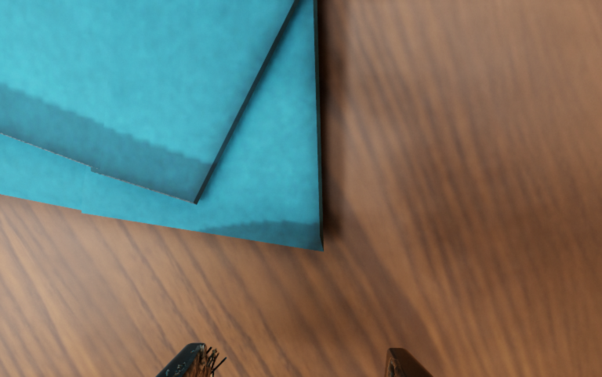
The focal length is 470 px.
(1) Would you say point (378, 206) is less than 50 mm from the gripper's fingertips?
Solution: no
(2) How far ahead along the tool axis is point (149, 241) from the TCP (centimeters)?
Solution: Roughly 6.5 cm.
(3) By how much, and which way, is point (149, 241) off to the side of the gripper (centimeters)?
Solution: 5.2 cm left, more or less.
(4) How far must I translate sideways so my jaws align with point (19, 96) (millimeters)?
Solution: Best guess: 77 mm left.
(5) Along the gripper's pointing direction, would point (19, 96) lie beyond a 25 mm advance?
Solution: yes
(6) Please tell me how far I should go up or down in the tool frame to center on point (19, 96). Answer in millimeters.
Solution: Go 44 mm up.
